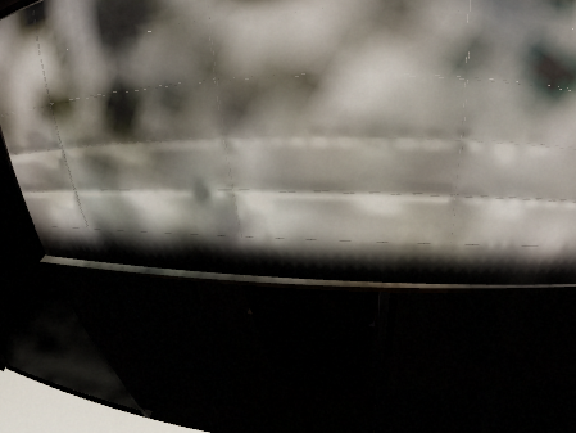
more distant of the spot at pixel (371, 406) / the spot at pixel (531, 156) = the spot at pixel (371, 406)
more distant of the spot at pixel (125, 206) / the spot at pixel (248, 4) = the spot at pixel (125, 206)
more distant of the spot at pixel (323, 387) / the spot at pixel (185, 264) = the spot at pixel (323, 387)
camera-to-spot at pixel (155, 393) distance = 139.5 cm
Distance (the spot at pixel (531, 156), the spot at pixel (185, 264)) = 72.9 cm
